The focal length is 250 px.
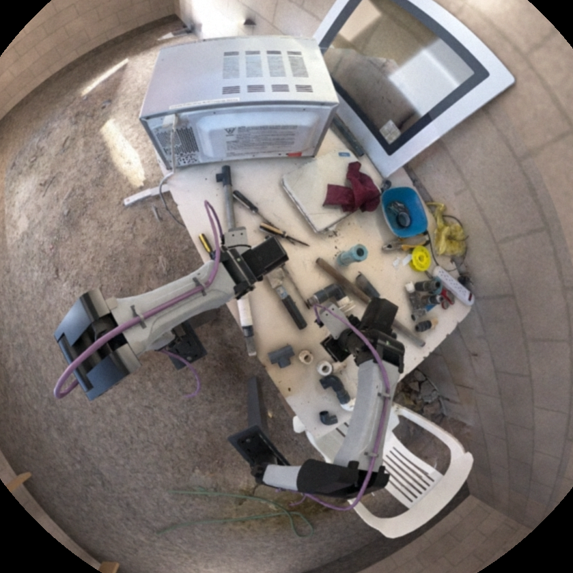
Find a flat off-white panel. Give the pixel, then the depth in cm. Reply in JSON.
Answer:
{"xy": [298, 179], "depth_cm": 67.2}

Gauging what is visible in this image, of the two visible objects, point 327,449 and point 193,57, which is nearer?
point 193,57

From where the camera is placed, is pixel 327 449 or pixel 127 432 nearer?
pixel 327 449

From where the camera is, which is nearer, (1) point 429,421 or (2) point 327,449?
(1) point 429,421

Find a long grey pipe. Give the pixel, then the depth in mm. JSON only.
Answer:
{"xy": [244, 311], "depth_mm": 630}

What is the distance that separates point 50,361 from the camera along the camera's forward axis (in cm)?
111.4

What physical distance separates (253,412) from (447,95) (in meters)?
1.251

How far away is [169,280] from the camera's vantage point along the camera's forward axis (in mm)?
1331

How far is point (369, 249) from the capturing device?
72.6 centimetres

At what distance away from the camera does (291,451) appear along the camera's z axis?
134.1 cm

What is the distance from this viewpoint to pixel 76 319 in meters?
0.187

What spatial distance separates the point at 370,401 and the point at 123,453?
5.774ft

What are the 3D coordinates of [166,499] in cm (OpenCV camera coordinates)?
(-84.3, 152.8, 114.5)

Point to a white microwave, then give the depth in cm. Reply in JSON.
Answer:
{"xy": [232, 76], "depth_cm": 42.0}

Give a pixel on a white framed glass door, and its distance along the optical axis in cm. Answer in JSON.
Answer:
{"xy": [421, 74], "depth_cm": 43.1}

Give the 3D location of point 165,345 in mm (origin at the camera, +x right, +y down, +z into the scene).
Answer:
(-247, 124, 457)

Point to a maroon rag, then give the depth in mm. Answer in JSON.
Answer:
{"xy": [341, 194], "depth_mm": 660}

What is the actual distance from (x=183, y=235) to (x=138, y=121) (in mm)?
1081

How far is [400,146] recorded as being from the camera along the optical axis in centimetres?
62.7

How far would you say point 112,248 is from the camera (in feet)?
4.194

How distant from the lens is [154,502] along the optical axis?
1.126 m

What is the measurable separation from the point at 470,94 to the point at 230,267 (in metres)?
0.721
